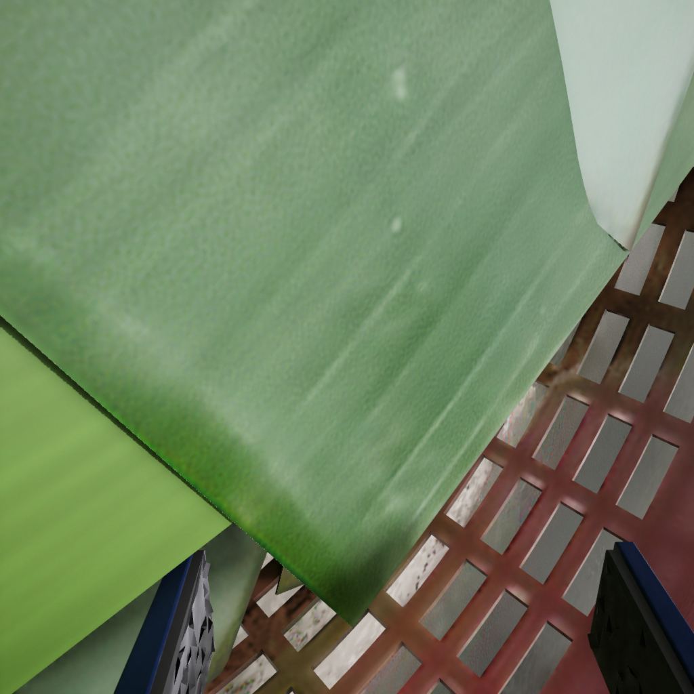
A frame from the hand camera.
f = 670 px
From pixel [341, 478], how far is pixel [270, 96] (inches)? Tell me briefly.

2.9 inches

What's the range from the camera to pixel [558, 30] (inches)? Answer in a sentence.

It's roughly 5.4 inches from the lens.

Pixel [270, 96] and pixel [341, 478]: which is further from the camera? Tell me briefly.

Looks like pixel [341, 478].

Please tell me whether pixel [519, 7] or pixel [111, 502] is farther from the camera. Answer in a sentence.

Pixel [519, 7] lies farther out.

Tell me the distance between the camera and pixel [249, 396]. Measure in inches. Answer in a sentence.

Its depth is about 4.4 inches.

